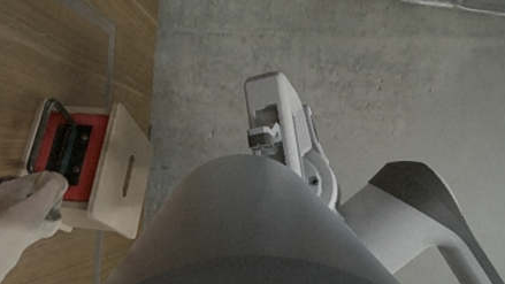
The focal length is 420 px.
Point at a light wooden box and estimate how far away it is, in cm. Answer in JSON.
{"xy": [105, 202], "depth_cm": 50.5}
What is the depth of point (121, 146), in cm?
53.8
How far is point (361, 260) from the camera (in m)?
0.07
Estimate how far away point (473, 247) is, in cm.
44.1
